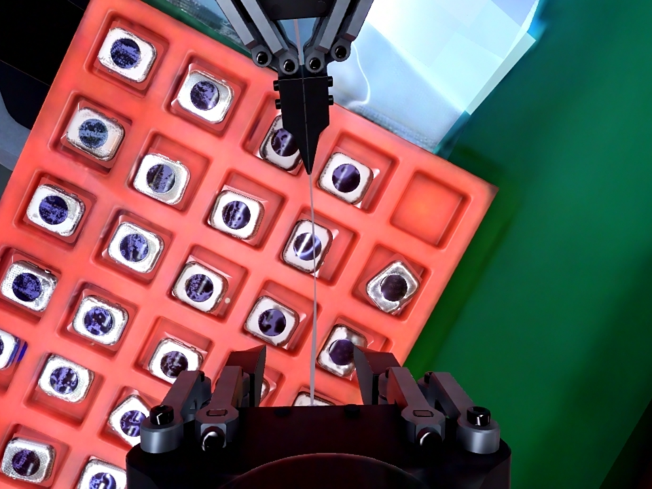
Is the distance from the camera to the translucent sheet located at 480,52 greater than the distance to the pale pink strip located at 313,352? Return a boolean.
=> True
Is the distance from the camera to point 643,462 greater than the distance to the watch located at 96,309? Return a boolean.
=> True
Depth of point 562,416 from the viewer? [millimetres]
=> 495 mm.
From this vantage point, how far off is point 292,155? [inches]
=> 17.0 in.
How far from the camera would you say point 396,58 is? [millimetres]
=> 453 mm.
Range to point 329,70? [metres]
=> 0.450 m.
